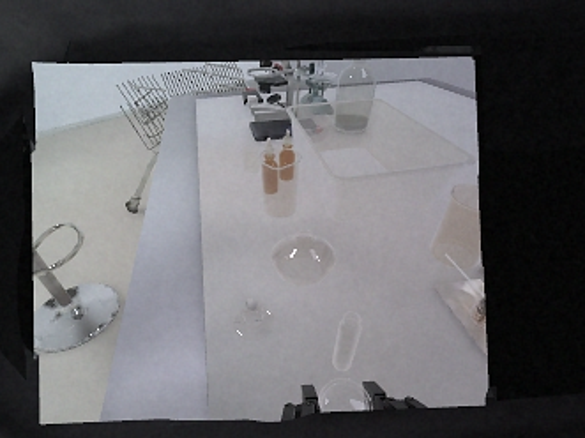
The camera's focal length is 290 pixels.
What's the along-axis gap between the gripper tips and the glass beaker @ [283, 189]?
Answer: 27.3 cm.
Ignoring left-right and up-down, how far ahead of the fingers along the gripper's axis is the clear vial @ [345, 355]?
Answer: 8.9 cm.
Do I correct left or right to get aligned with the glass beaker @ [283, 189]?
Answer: Left.
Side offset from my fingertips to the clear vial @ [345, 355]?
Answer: Right: 2.7 cm.
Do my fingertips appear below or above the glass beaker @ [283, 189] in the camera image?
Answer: Below.
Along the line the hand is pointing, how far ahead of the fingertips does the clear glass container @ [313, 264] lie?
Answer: 17.0 cm.
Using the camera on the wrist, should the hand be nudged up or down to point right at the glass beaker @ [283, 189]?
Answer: Up.
